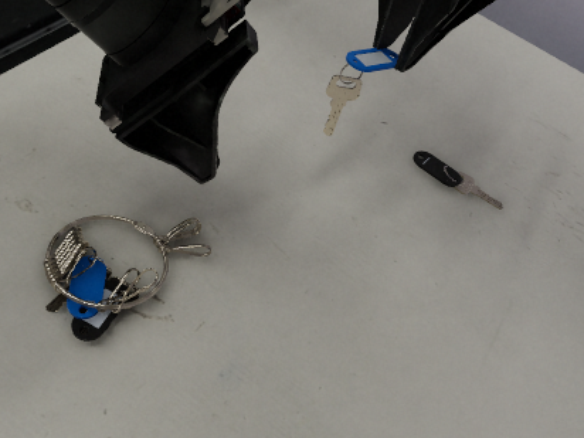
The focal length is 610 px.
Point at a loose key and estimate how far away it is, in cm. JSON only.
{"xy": [442, 172], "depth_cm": 56.2}
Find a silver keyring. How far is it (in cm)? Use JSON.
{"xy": [73, 240], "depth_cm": 41.7}
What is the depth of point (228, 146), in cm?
52.4
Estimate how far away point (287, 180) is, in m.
0.516
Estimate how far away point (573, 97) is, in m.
0.701
